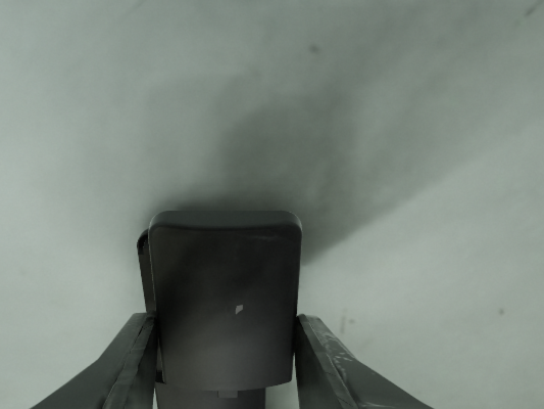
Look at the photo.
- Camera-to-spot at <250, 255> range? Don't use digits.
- one hundred twenty-four millimetres
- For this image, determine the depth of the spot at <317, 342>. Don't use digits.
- one hundred sixteen millimetres
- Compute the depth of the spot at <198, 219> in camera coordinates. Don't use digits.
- one hundred twenty-three millimetres
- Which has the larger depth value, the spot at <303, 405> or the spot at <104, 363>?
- the spot at <303, 405>
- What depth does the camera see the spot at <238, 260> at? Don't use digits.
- one hundred twenty-five millimetres
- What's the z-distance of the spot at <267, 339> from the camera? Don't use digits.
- one hundred forty millimetres
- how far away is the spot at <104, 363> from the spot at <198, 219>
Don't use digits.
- thirty-nine millimetres
